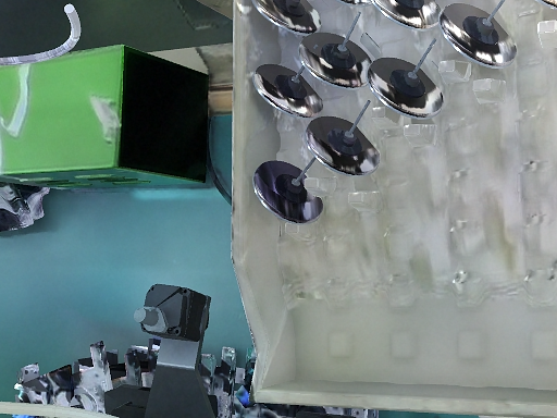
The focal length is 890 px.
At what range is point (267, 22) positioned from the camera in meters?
0.46

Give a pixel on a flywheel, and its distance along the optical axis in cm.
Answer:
[335,147], 42.1 cm

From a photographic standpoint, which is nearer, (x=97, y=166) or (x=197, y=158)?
(x=97, y=166)

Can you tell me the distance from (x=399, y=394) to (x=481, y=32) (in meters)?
0.16

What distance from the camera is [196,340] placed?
0.46 meters

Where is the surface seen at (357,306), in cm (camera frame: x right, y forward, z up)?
(3.8, 43.2, -4.7)

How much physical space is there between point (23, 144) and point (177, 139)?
112 mm

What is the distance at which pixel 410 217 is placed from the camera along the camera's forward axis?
422mm

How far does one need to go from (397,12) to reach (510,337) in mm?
155

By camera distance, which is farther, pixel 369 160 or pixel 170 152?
pixel 170 152

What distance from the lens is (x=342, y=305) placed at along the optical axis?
0.43m

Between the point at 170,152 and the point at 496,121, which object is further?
the point at 170,152

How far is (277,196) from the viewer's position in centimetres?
43.3

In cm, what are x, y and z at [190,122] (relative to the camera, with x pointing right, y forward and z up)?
(-6.6, 67.3, 6.5)

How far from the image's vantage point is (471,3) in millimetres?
418

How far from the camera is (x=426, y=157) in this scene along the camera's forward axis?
0.42 metres

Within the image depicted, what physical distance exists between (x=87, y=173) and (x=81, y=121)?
0.128 feet

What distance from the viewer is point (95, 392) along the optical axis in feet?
1.96
